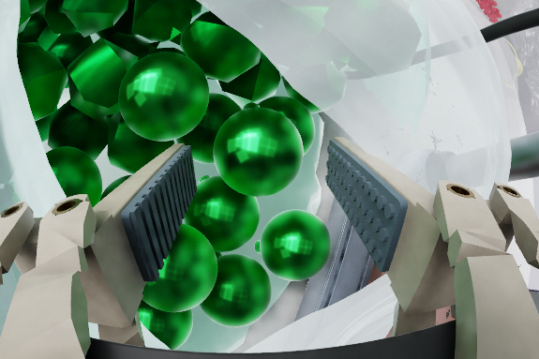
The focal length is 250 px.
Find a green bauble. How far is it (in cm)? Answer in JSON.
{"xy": [270, 160], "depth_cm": 8.9}
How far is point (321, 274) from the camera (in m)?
0.140
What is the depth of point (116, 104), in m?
0.095
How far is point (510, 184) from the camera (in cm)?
21.8
